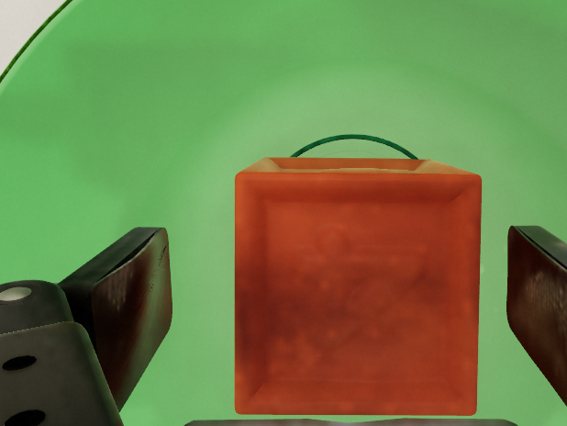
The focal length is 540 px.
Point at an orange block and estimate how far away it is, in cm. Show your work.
Location: (325, 249)
Endpoints: (235, 285), (479, 287)
Size in pixels = √((479 - 235)² + (287 - 285)²) = 244 px
Real size ≈ 5.3 cm
Depth = focal length · real size / size in pixels = 540 · 5.3 / 244 = 11.7 cm
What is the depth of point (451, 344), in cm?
12.0
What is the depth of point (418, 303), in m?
0.120
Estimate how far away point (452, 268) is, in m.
0.119
